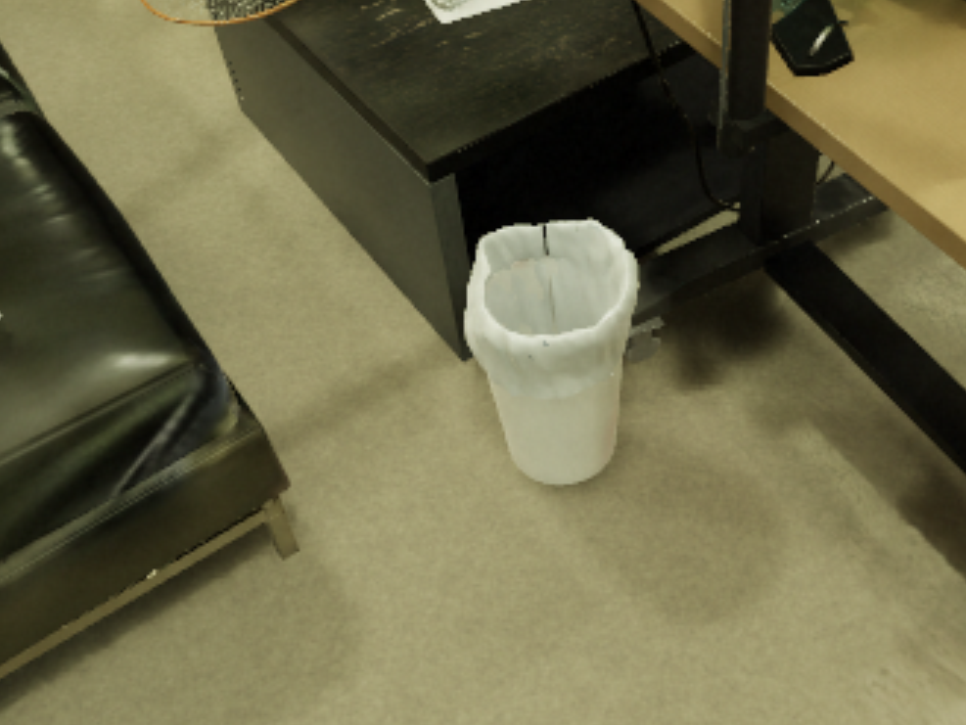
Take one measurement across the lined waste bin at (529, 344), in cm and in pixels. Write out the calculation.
Physical size: about 19.3 cm
Opposite edges: (467, 336), (622, 359)
Size in the image = sqrt((622 - 467)^2 + (359 - 336)^2) = 157 px
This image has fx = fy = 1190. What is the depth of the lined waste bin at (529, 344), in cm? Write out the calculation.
Depth = focal length * physical size / size in the image = 1190 * 19.3 / 157 = 146.3 cm
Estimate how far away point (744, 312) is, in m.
1.843
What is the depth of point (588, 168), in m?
2.044
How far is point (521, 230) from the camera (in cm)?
149.1
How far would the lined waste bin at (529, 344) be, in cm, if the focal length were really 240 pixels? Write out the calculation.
Depth = focal length * physical size / size in the image = 240 * 19.3 / 157 = 29.5 cm
